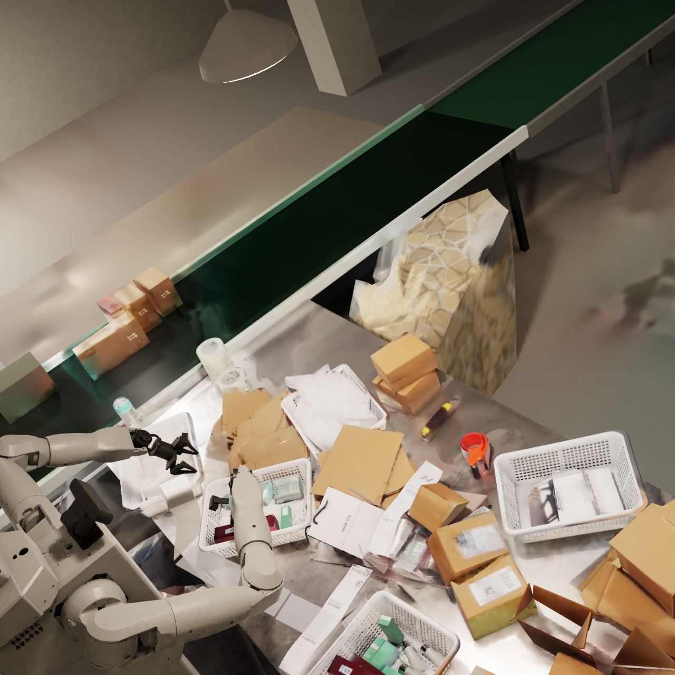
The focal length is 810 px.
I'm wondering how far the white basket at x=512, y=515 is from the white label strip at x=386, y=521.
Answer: The distance is about 39 cm.
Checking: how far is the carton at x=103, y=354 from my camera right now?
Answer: The camera is 382 cm from the carton at x=103, y=354.
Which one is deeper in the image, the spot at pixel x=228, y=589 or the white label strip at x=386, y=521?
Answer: The white label strip at x=386, y=521 sits farther back.
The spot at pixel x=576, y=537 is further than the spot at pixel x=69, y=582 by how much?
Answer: Roughly 48 cm.
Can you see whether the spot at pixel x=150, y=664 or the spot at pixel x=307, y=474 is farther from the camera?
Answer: My answer is the spot at pixel x=307, y=474.
